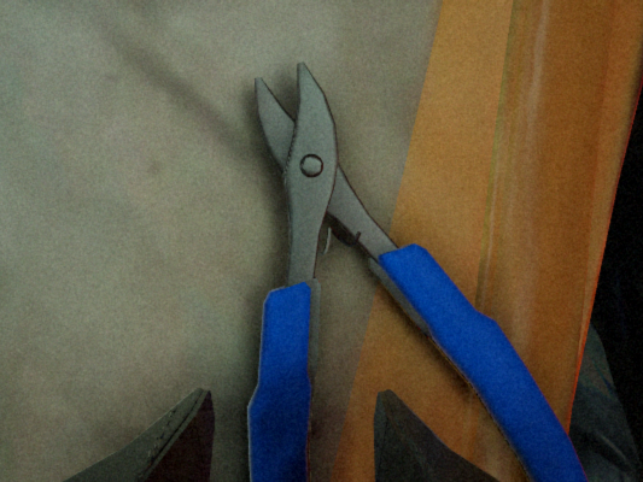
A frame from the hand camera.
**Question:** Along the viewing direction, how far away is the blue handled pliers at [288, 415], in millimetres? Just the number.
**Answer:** 155

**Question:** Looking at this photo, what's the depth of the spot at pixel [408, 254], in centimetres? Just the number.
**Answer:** 15.9

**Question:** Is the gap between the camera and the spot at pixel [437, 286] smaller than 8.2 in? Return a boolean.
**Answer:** True

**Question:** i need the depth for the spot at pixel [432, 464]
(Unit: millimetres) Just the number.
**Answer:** 99

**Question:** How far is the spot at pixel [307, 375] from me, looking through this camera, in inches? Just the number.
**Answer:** 6.2

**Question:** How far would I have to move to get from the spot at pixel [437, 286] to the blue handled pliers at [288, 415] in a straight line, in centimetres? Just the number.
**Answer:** 4.2

